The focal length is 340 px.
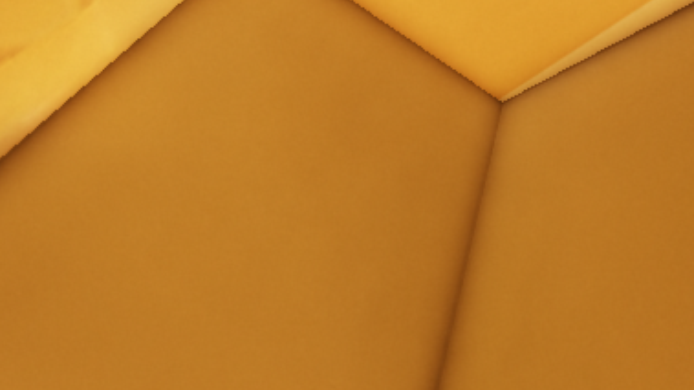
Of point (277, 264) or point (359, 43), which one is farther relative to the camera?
point (359, 43)

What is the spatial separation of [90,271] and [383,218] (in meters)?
0.133

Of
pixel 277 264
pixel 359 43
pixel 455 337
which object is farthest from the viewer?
pixel 359 43

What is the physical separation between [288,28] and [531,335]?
0.199 metres

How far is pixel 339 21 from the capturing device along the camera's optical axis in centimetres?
21.6

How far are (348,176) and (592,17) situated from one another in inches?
6.09

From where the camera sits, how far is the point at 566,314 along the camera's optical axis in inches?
5.61

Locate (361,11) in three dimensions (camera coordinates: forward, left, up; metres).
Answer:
(0.225, -0.009, 0.126)

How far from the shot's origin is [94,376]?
12.6 cm

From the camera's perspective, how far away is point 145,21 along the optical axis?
0.157 meters

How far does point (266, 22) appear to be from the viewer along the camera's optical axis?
0.194 meters

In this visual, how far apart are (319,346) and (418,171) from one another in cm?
11.0

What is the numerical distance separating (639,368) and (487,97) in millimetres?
182

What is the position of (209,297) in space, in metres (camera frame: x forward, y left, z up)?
(0.147, 0.059, -0.042)

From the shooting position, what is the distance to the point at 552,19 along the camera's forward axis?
7.50 inches

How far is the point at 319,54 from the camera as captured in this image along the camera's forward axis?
0.664 ft

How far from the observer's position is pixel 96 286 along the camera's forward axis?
13.2cm

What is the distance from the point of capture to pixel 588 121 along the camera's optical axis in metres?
0.180

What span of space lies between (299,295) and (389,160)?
0.296 ft

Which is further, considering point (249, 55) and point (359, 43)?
point (359, 43)

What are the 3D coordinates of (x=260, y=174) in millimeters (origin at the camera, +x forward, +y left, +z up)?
(169, 44, 11)

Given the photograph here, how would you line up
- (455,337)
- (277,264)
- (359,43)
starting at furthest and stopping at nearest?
(359,43)
(455,337)
(277,264)
